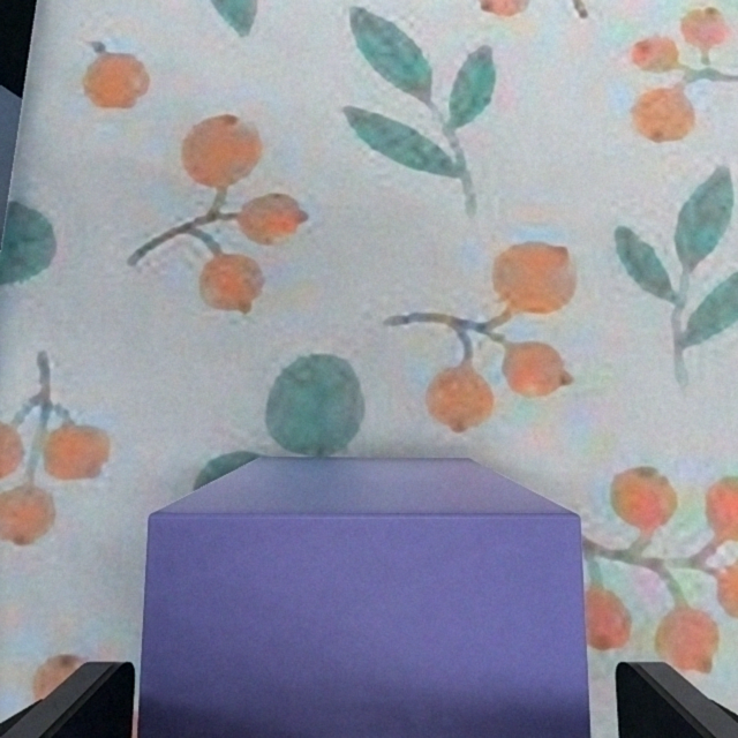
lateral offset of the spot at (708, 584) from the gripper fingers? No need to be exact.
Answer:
right by 0.11m
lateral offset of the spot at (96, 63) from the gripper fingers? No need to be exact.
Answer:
left by 0.10m
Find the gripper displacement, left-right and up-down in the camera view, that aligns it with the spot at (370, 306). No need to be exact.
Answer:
left by 0.00m, then up by 0.09m
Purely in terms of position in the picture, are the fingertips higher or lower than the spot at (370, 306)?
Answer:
lower
